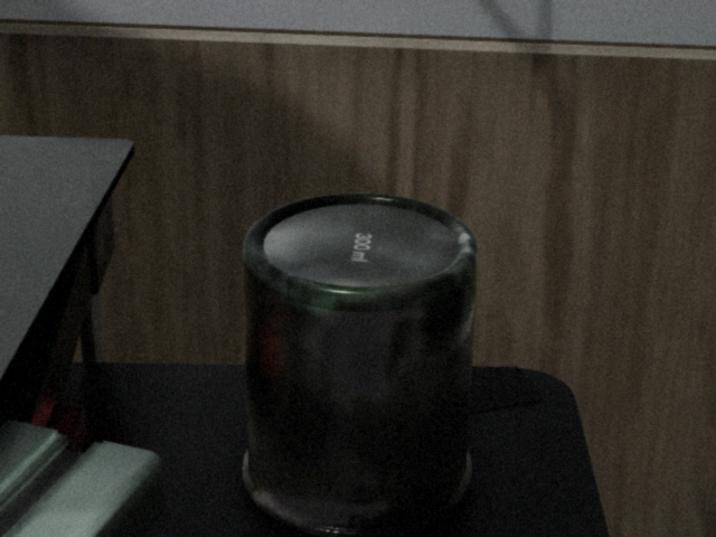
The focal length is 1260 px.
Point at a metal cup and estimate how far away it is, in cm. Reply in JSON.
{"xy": [393, 391], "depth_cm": 30.5}
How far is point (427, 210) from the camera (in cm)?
33.6
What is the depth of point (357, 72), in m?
0.83
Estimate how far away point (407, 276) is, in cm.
30.4
